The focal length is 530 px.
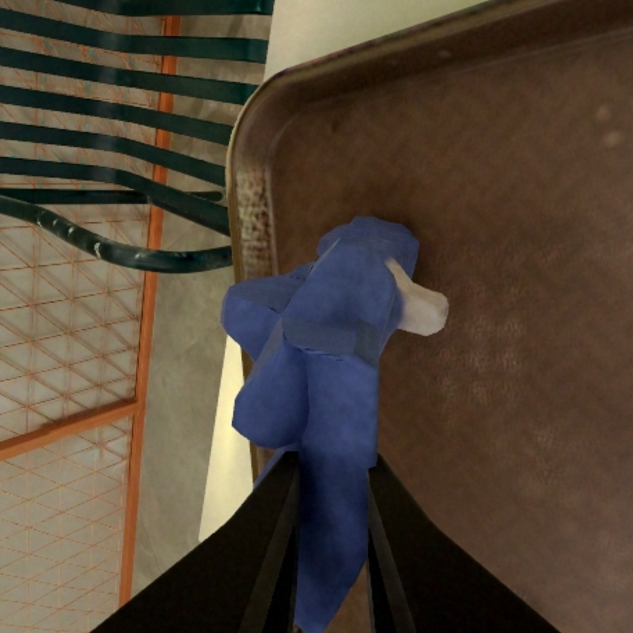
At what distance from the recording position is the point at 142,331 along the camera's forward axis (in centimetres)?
174.1

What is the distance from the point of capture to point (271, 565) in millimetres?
74

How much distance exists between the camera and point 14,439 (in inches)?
60.63

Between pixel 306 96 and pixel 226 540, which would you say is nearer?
pixel 226 540

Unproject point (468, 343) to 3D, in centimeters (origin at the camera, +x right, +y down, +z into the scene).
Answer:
(7.5, 1.3, 26.4)

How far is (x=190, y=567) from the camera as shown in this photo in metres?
0.066

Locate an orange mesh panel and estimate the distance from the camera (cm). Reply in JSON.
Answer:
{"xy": [0, 454], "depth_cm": 149.3}

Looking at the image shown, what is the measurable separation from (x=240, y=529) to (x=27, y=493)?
187.1cm

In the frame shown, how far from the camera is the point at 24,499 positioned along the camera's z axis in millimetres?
1634

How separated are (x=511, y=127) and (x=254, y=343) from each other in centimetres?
18.0

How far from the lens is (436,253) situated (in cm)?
26.6

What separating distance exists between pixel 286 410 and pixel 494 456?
19.5cm

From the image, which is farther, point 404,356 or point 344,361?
point 404,356

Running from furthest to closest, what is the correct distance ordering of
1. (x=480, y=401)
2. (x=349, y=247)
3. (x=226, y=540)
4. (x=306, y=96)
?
(x=306, y=96), (x=480, y=401), (x=349, y=247), (x=226, y=540)

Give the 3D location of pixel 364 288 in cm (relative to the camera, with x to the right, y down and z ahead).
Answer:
(1.1, -0.6, 11.9)

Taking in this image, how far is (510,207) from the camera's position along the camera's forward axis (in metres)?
0.239

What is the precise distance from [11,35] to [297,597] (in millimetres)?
1395

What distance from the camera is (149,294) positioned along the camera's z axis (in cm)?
168.6

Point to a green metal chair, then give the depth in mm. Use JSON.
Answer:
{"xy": [104, 250], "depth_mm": 744}

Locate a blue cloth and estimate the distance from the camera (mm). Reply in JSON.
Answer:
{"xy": [300, 374], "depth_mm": 104}
